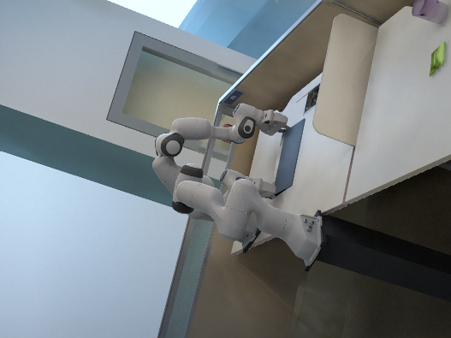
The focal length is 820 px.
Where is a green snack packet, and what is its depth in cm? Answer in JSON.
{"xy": [439, 59], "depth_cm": 280.6}
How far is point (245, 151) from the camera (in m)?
4.668
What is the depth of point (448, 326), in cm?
363.0
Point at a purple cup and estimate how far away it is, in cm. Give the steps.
Position in the image: (421, 11)
Opposite edges: (413, 4), (446, 14)
Apparent size = √((446 - 413)² + (14 - 4)²) = 34 px
Actual size ≈ 12.9 cm
Depth = focal length · actual size / apparent size = 820 · 12.9 / 34 = 311.1 cm
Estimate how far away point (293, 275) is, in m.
4.585
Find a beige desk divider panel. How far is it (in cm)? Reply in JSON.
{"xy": [342, 104], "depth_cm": 333.2}
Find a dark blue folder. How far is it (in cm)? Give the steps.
Position in the image: (279, 179)
Opposite edges: (280, 193), (293, 125)
Apparent size = √((293 - 280)² + (193 - 125)²) = 69 px
Actual size ≈ 36.1 cm
Depth = focal length · actual size / apparent size = 820 · 36.1 / 69 = 429.0 cm
